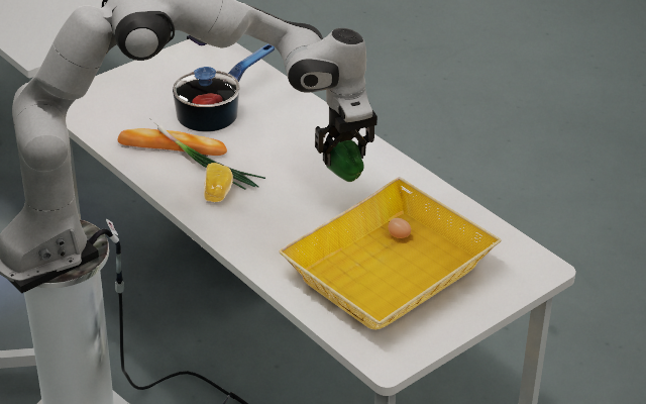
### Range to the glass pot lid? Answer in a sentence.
The camera is 359 cm from the glass pot lid.

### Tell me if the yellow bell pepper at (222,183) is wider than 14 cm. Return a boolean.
false

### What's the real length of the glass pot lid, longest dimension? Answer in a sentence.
I make the glass pot lid about 17 cm.

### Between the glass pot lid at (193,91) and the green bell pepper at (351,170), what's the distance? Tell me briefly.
roughly 59 cm

